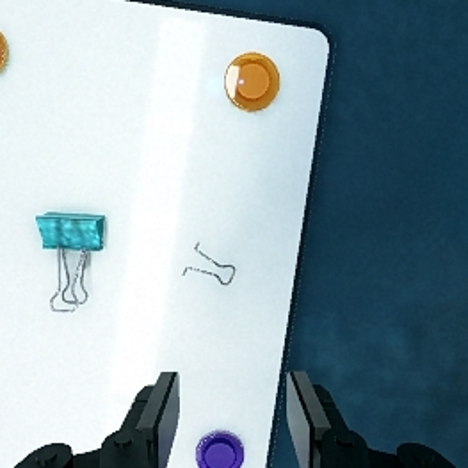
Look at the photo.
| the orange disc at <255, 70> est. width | 1.2 inches |
